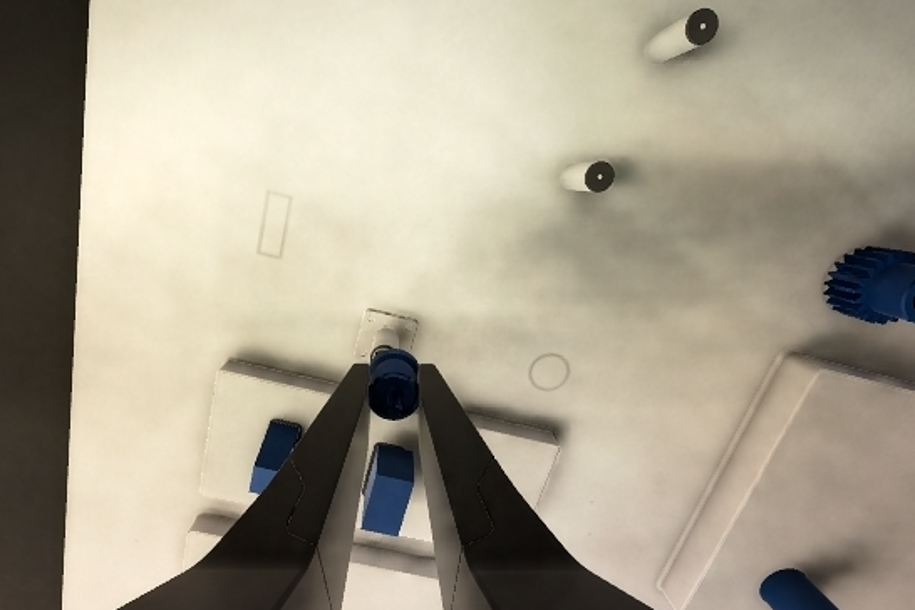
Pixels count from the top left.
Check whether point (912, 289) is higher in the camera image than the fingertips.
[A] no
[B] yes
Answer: B
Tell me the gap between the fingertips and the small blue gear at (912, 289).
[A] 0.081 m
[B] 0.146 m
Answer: B
